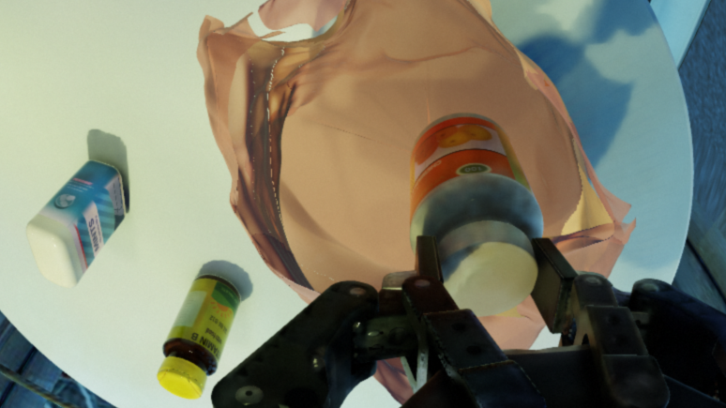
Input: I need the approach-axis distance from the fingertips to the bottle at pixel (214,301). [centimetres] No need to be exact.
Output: 15 cm
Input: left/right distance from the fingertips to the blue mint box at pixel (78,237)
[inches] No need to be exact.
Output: Left 10 in
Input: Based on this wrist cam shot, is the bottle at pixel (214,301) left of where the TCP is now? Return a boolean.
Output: True
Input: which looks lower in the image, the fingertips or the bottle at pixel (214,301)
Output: The bottle at pixel (214,301)
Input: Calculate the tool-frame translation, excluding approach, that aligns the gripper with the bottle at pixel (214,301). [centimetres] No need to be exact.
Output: Left 19 cm, down 11 cm
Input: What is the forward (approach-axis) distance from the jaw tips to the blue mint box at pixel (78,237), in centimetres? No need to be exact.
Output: 8 cm
